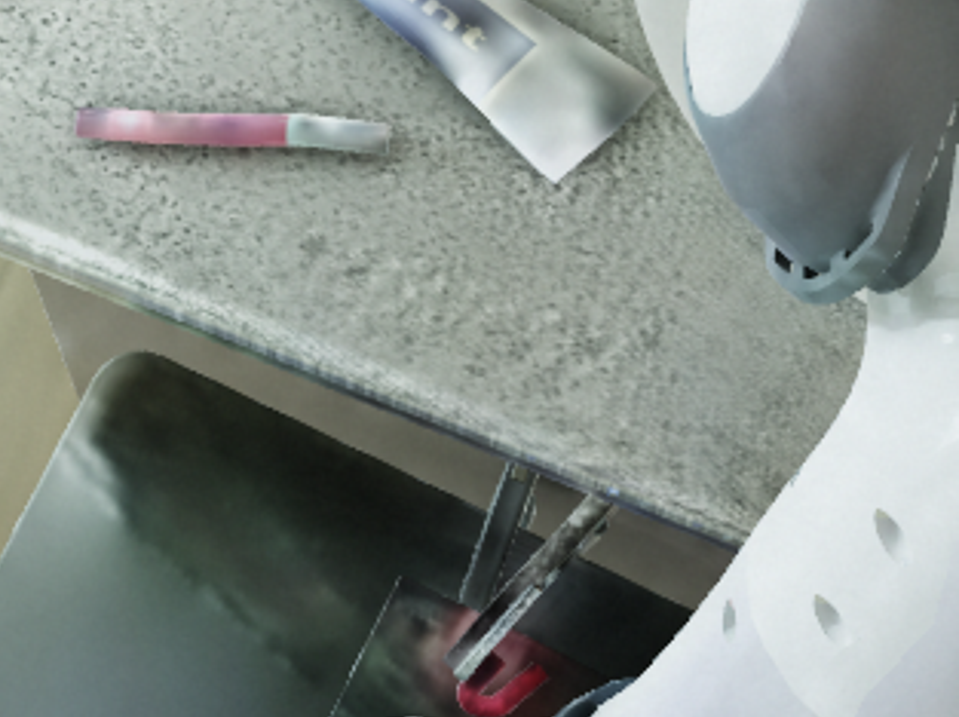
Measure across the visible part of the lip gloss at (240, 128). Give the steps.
Physical span ≈ 12.1 cm
Edge pixels: (76, 120), (388, 137)
Span in the image = √((388 − 76)² + (137 − 120)²) = 312 px
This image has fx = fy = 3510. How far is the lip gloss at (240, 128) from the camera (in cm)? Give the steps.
Depth = focal length × physical span ÷ span in the image = 3510 × 12.1 ÷ 312 = 136.1 cm
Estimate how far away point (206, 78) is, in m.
1.383
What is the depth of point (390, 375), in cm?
134.7
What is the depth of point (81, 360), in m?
1.712
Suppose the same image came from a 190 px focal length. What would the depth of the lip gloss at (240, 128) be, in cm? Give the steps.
Depth = focal length × physical span ÷ span in the image = 190 × 12.1 ÷ 312 = 7.4 cm
